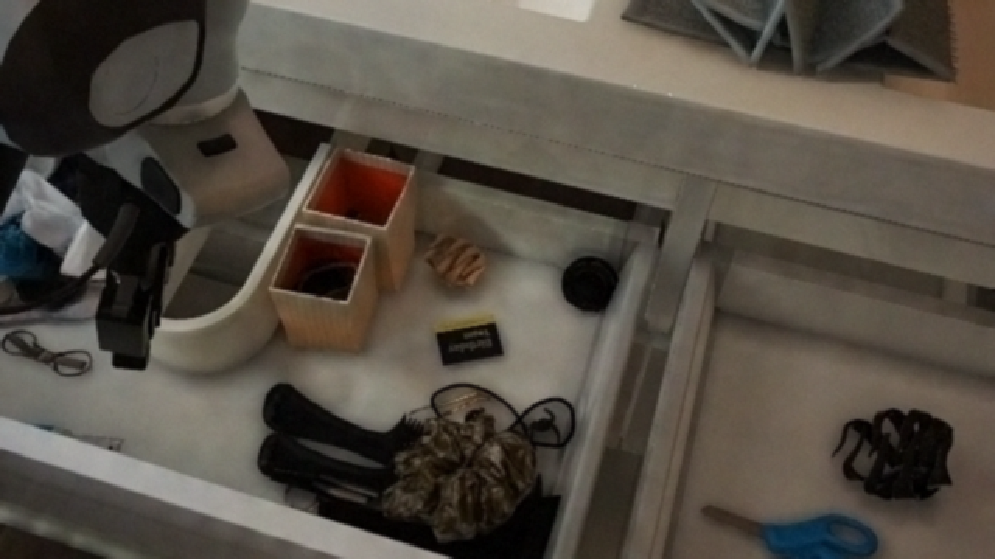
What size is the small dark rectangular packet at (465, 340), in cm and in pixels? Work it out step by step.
Physical span ≈ 5.2 cm
Edge pixels: (438, 346), (498, 334)
Span in pixels = √((498 − 438)² + (346 − 334)²) = 61 px
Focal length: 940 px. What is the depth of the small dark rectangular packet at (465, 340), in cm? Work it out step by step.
Depth = focal length × physical span / span in pixels = 940 × 5.2 / 61 = 80.1 cm
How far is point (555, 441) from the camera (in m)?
0.748
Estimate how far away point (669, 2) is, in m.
0.639
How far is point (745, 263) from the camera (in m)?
0.759
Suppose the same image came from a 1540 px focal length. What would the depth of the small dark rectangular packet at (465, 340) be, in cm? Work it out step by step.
Depth = focal length × physical span / span in pixels = 1540 × 5.2 / 61 = 131.3 cm
